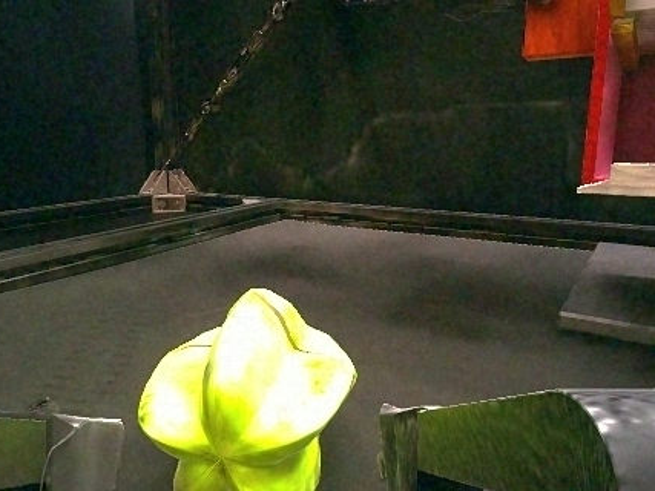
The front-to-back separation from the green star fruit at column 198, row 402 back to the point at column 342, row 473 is 0.032 m.
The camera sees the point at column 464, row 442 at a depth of 0.068 m.
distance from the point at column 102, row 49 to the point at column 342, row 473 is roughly 0.546 m
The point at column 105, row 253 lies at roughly 0.355 m from the camera.
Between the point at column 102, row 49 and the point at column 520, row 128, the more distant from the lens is the point at column 102, row 49.
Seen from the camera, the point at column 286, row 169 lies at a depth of 0.545 m.
